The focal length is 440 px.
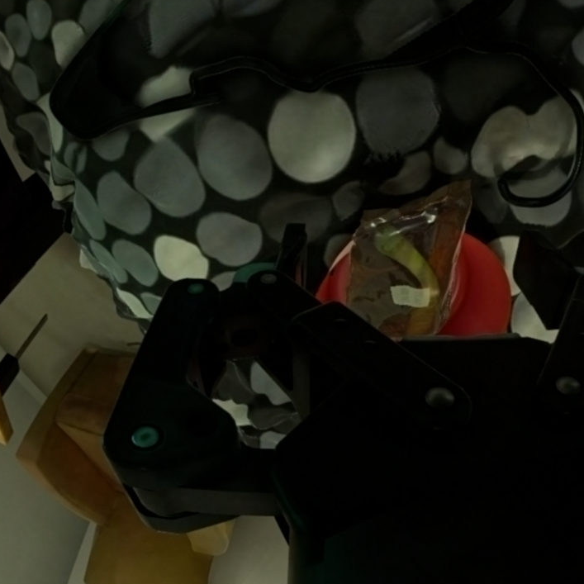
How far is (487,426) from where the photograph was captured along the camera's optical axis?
0.234 ft

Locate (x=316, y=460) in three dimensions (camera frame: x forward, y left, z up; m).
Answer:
(0.069, -0.003, -0.028)

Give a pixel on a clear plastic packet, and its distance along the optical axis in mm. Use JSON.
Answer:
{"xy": [413, 264], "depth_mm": 198}

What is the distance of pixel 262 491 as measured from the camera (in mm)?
70

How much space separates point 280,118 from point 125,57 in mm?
94

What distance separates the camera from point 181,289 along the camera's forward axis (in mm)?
109

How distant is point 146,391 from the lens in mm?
79

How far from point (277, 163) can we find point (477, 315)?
162mm

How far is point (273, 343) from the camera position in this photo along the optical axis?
118 millimetres

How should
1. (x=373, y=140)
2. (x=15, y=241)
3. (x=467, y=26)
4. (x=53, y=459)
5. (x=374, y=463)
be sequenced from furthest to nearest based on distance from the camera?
(x=53, y=459) > (x=15, y=241) > (x=373, y=140) > (x=467, y=26) > (x=374, y=463)

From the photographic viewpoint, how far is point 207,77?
19.9cm

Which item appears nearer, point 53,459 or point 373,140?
point 373,140

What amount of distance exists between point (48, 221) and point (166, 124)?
1.349 feet

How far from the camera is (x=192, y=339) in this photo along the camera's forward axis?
94 millimetres

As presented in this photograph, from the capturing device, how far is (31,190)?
0.505 meters

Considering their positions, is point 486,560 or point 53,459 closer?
point 486,560

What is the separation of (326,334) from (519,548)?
0.059 m

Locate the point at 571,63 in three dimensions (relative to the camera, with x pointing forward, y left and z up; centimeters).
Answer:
(16.7, -14.3, 11.3)
